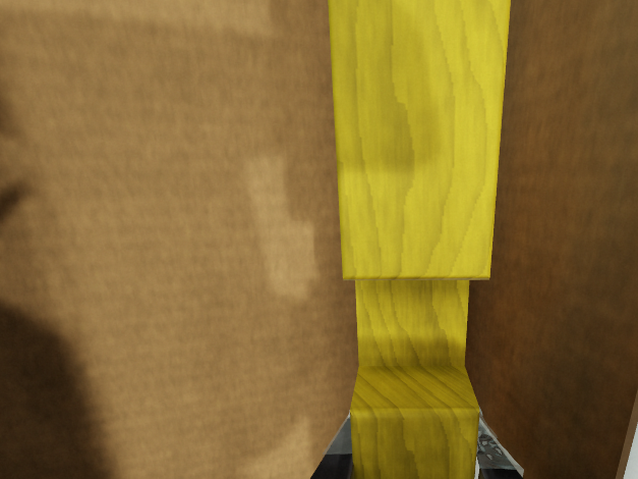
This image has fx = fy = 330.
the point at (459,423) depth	5.7 cm
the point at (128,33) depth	10.3 cm
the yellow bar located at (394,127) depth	5.2 cm
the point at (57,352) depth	11.5 cm
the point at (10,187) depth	10.7 cm
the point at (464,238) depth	5.1 cm
